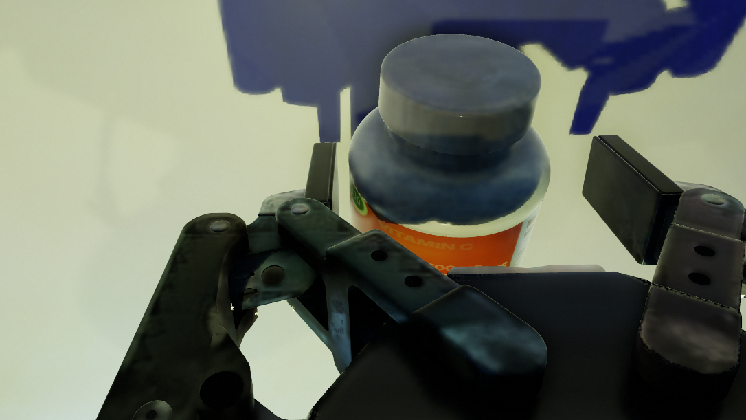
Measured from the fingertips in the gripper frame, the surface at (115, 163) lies five inches to the left, zero inches down and zero inches forward.
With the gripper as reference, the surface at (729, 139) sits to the right.
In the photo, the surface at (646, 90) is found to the right of the gripper.
